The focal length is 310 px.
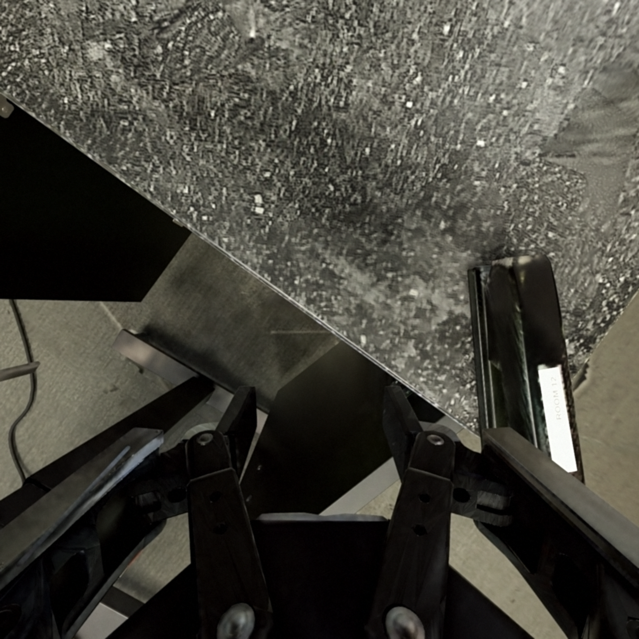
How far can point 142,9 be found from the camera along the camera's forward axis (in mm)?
205

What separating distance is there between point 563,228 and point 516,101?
0.09m

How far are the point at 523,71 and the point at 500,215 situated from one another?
99 millimetres

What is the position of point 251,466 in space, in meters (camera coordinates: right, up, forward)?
(-0.109, -0.237, 0.500)

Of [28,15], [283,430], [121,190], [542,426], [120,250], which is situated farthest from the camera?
[120,250]

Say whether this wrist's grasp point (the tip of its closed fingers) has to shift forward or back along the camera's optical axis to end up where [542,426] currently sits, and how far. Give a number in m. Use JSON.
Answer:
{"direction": "forward", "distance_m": 0.022}

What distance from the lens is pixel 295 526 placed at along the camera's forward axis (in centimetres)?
7.0

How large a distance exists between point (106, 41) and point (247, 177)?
5.01 inches

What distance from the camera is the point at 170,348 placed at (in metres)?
1.07

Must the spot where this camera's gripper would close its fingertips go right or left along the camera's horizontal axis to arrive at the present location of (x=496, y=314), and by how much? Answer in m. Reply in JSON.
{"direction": "right", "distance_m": 0.111}

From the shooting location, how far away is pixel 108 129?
0.681 feet

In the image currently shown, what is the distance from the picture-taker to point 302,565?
0.06 meters

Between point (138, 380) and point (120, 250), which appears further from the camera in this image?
point (138, 380)

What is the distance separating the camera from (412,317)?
218 millimetres

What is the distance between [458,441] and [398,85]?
0.744 feet

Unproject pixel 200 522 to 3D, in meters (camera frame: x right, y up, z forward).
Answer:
(-0.025, -0.042, 0.065)

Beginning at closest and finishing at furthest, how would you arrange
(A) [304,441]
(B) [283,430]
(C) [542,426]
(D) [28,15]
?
(C) [542,426] < (D) [28,15] < (A) [304,441] < (B) [283,430]

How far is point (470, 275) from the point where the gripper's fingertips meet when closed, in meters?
0.14

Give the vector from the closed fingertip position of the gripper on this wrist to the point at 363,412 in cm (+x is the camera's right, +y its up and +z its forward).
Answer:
(5.4, -7.6, 23.2)

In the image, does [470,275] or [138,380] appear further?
[138,380]

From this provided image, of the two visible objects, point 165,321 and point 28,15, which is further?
point 165,321

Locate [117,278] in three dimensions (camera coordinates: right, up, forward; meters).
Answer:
(-0.504, 0.103, 0.772)

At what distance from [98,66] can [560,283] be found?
34.8 centimetres

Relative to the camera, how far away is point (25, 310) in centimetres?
105.4

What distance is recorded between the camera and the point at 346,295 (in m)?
0.22

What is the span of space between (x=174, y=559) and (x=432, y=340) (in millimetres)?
1354

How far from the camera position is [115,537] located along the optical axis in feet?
0.29
